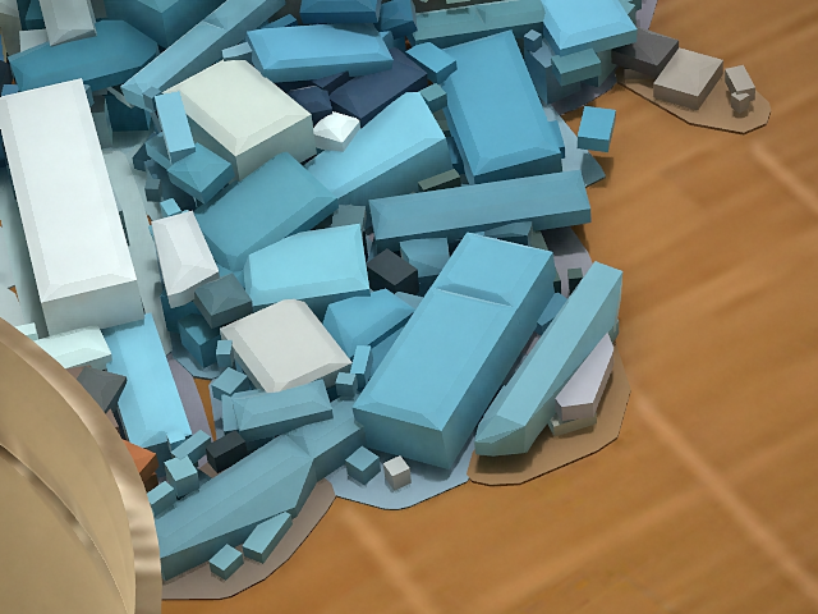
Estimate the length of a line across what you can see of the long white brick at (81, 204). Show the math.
Real span ≈ 1.7 cm
Edge pixels: (21, 219), (114, 197)
Span in the image = √((114 - 21)² + (219 - 197)²) = 96 px
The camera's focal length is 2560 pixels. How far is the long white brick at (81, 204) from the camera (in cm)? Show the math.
Distance = focal length · real span / span in the image = 2560 · 1.7 / 96 = 45.3 cm
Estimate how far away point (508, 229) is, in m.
0.47
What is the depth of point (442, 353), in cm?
44.5
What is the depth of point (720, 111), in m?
0.50
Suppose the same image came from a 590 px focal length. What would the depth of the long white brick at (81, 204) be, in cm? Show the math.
Distance = focal length · real span / span in the image = 590 · 1.7 / 96 = 10.4 cm
